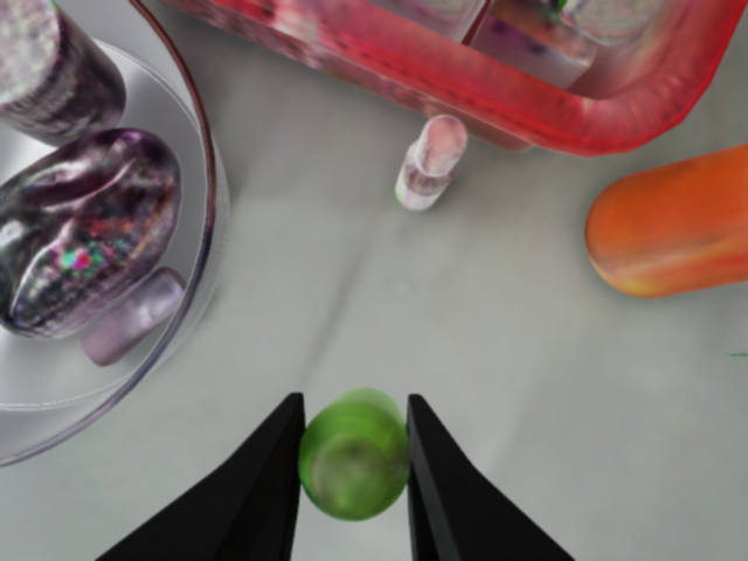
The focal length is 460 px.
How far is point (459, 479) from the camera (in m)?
0.071
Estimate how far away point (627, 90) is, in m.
0.156
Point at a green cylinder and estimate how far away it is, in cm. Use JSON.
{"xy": [369, 475], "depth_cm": 9.6}
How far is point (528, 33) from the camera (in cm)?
16.6
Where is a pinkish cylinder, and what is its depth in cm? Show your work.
Location: (123, 318)
Opposite edges: (89, 357), (180, 276)
Size in the image = √((180 − 89)² + (357 − 276)²) = 122 px
True size ≈ 5.0 cm
Depth = focal length × true size / size in the image = 460 × 5.0 / 122 = 18.9 cm
